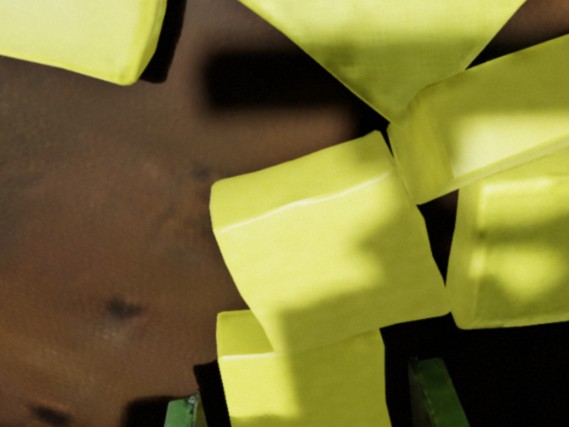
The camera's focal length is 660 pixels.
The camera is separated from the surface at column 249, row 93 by 13.6 centimetres.
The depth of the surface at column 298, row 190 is 13.4 centimetres.
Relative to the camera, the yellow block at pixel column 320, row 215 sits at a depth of 13.2 centimetres.
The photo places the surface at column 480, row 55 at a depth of 13.5 centimetres.
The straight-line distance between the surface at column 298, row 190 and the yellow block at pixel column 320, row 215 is 0.7 centimetres.
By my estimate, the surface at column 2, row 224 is 14.8 centimetres from the camera.
